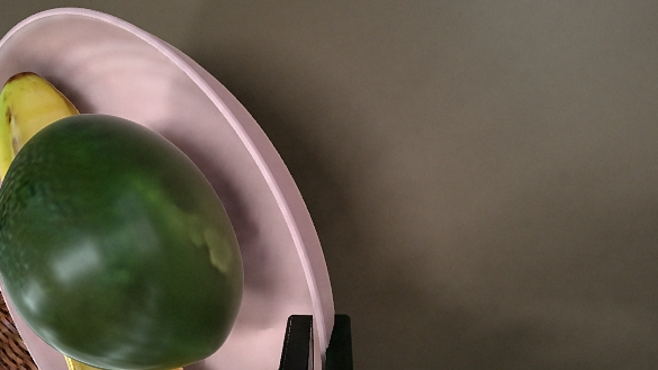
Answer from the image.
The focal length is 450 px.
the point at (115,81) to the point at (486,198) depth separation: 2.5 centimetres.
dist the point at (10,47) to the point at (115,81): 3.7 centimetres.
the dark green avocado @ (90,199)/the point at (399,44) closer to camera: The dark green avocado @ (90,199).
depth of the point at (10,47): 17.1 centimetres.
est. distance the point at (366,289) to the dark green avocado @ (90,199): 11.7 centimetres.
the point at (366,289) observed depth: 19.5 centimetres.
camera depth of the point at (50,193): 11.7 centimetres.
